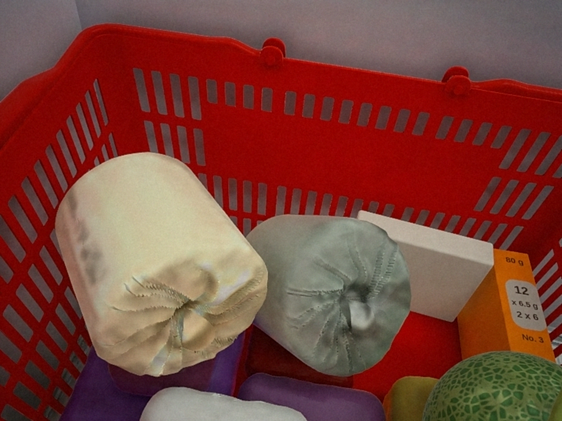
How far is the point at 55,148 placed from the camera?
331 mm

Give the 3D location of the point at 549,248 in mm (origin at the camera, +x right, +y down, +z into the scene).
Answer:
(245, 34, 433)

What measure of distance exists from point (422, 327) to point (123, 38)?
0.385 meters

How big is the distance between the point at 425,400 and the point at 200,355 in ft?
0.622

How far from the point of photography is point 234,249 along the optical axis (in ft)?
0.852

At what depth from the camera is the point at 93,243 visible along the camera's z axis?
0.264m

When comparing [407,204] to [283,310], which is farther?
[407,204]

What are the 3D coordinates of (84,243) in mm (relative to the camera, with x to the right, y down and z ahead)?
(-112, 19, 270)

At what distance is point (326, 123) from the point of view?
401 mm

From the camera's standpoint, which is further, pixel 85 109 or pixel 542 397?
pixel 85 109

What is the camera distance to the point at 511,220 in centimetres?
44.1

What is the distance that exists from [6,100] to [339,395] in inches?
12.24

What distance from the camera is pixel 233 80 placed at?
0.386 metres

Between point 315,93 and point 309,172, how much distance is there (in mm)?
79

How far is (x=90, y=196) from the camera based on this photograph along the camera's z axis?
0.952 ft

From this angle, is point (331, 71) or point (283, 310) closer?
point (283, 310)

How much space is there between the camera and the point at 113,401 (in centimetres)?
34.9

